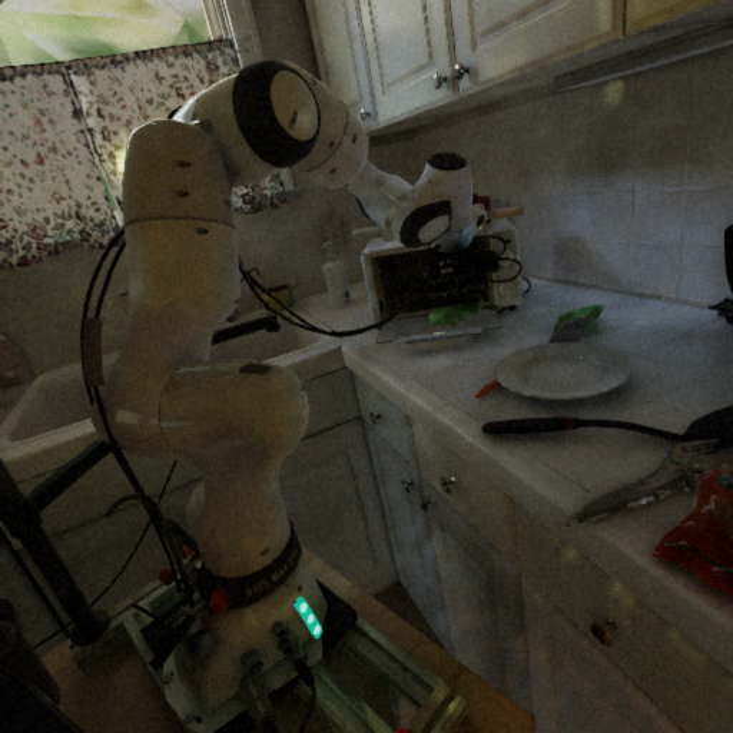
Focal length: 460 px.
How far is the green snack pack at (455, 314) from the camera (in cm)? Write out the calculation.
Physical size: about 11.7 cm
Opposite edges: (429, 320), (480, 309)
Size in pixels = sqrt((480 - 429)^2 + (320 - 309)^2) = 52 px
Depth = focal length * physical size / size in pixels = 460 * 11.7 / 52 = 103.5 cm
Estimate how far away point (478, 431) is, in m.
0.69
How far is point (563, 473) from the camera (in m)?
0.57
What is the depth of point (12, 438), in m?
1.07
